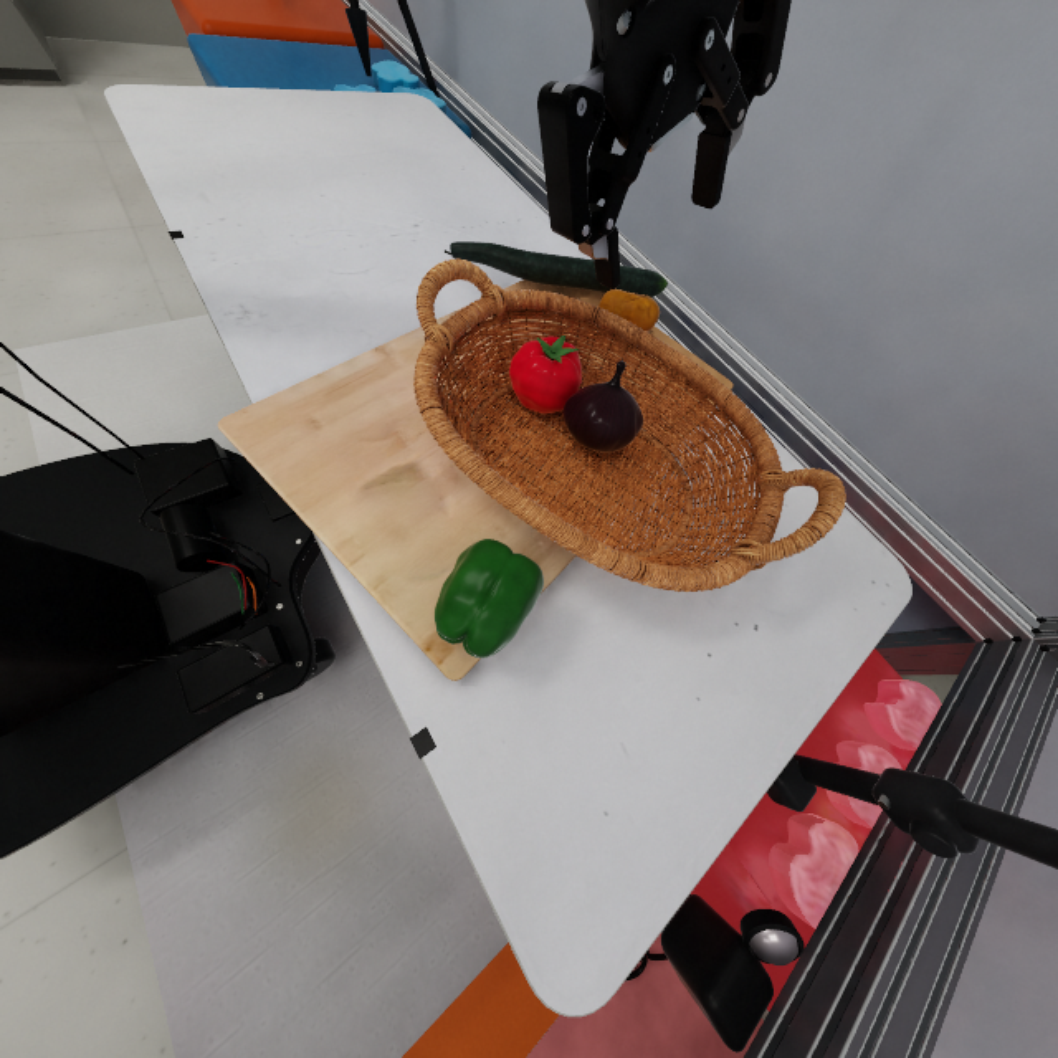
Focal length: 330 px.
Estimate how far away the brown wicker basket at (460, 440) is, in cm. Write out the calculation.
Real size: about 37.8 cm
Edge pixels: (418, 318), (788, 558)
Size in the image = sqrt((788 - 418)^2 + (558 - 318)^2) = 441 px
Distance = focal length * real size / size in the image = 330 * 37.8 / 441 = 28.3 cm
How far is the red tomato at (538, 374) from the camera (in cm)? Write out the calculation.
Real size: about 7.9 cm
Edge pixels: (510, 377), (581, 372)
Size in the image = sqrt((581 - 510)^2 + (377 - 372)^2) = 71 px
Distance = focal length * real size / size in the image = 330 * 7.9 / 71 = 36.7 cm
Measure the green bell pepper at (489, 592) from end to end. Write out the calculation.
Real size: about 8.4 cm
Edge pixels: (461, 642), (512, 552)
Size in the image = sqrt((512 - 461)^2 + (642 - 552)^2) = 103 px
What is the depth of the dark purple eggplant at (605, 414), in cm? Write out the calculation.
Real size: about 7.3 cm
Edge pixels: (573, 438), (632, 396)
Size in the image = sqrt((632 - 573)^2 + (438 - 396)^2) = 72 px
Distance = focal length * real size / size in the image = 330 * 7.3 / 72 = 33.5 cm
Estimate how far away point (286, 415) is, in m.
0.349
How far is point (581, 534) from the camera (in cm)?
25.9
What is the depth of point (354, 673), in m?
0.713
